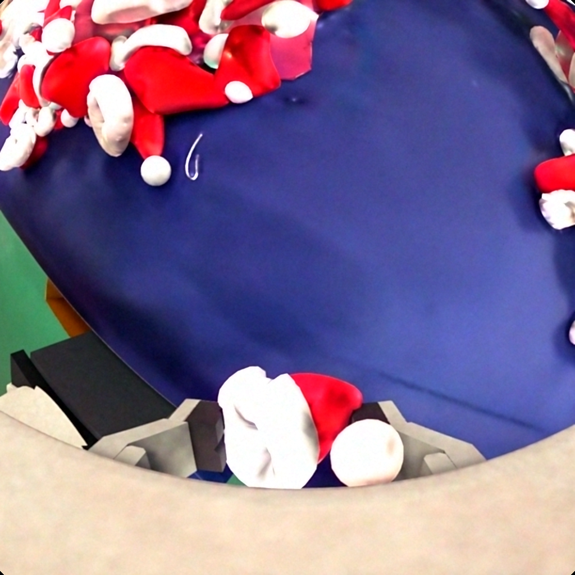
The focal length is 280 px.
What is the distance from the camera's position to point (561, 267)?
0.097 m

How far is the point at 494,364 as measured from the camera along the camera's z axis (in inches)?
4.37

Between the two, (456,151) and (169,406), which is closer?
(456,151)

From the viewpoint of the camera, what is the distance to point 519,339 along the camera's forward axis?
107mm

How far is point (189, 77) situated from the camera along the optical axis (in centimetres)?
10.2

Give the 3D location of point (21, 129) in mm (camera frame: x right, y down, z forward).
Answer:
(-207, -123, 120)

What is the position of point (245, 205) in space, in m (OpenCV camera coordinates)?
(-0.019, -0.038, 0.124)

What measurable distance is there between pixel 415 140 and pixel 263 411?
0.408 ft

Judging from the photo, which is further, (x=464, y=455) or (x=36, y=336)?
(x=36, y=336)

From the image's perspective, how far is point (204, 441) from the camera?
6.8 centimetres

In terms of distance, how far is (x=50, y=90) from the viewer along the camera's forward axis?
0.088m

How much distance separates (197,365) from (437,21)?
0.790ft

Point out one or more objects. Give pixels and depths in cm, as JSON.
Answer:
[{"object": "little hat", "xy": [24, 135], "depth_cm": 12.1}]

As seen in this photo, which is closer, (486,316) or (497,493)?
(497,493)

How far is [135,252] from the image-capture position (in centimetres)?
14.0

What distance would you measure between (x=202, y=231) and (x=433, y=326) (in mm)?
119

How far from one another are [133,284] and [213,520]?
144mm

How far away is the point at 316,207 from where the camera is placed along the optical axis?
11.9 centimetres
